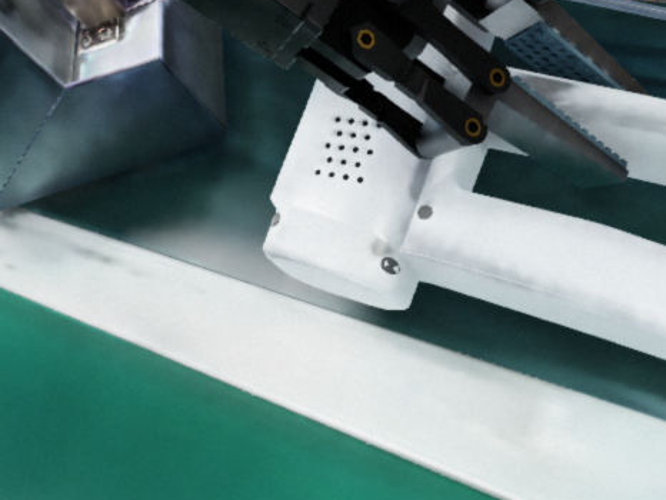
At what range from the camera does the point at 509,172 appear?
0.994 ft

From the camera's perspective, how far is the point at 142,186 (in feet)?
1.264

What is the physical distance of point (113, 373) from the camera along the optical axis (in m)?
0.343

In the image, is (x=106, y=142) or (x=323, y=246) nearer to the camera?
(x=323, y=246)

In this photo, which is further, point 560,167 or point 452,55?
point 560,167

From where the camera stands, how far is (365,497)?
0.272 m

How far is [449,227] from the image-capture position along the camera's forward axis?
0.235 meters

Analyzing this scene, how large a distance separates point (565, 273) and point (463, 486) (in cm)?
10.4

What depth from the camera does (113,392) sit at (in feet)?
1.111

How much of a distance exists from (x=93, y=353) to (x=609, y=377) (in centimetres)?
26.5

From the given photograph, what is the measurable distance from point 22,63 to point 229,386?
0.184 metres

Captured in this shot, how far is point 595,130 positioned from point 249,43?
132mm

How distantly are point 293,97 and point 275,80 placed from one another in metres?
0.020

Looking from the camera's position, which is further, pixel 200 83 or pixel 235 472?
pixel 200 83

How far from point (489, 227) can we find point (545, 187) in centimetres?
8.0

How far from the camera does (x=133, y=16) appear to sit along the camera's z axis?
0.332 meters

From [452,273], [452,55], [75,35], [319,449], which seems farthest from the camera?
[75,35]

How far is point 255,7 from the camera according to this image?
0.189 metres

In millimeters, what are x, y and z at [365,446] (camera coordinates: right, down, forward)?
(15, 87, 281)

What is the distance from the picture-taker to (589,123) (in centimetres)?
23.1

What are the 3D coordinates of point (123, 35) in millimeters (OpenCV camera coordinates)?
(-109, -113, 329)

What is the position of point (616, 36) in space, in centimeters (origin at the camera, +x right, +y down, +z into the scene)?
(14.4, -10.8, 31.0)

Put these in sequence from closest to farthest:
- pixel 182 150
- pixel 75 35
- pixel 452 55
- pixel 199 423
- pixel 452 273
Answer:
1. pixel 452 55
2. pixel 452 273
3. pixel 199 423
4. pixel 75 35
5. pixel 182 150
